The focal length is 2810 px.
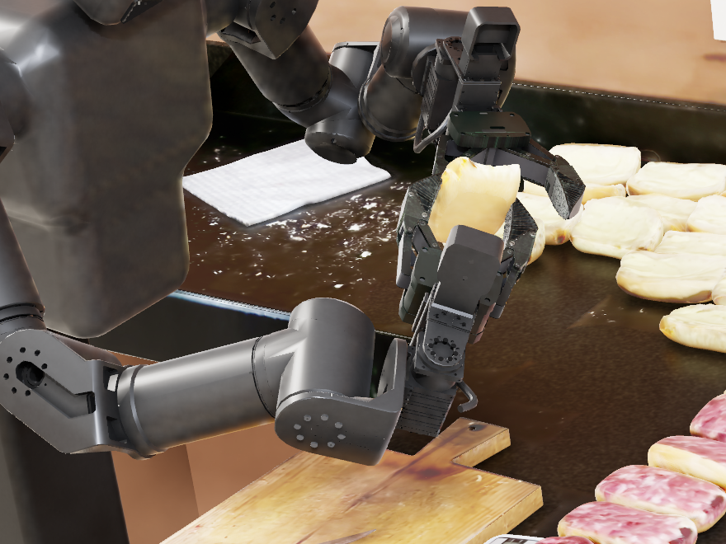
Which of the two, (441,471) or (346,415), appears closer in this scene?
(346,415)

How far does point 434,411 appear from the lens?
94.72 inches

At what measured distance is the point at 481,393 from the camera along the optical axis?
296.3cm

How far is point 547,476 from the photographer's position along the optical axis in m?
2.78

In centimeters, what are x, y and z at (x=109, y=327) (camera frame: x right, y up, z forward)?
(-25.7, -5.6, 284.7)

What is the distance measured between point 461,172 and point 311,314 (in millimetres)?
233

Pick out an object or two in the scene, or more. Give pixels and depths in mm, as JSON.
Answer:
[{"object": "white cloth", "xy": [278, 185], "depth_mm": 3558}]

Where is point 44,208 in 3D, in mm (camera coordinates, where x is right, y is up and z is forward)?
(-310, 61, 2727)

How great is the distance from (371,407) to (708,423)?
0.54 metres

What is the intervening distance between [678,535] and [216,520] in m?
0.47

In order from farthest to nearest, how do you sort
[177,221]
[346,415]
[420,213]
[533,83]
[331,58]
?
[533,83]
[331,58]
[177,221]
[420,213]
[346,415]

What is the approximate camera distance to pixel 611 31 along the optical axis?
3406 millimetres

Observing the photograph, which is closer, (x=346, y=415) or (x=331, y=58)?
(x=346, y=415)

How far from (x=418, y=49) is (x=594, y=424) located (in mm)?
428

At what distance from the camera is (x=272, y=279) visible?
3.31 meters

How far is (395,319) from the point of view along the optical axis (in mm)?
3160

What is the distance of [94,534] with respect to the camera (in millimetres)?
3130

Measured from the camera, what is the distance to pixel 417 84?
290.4 cm
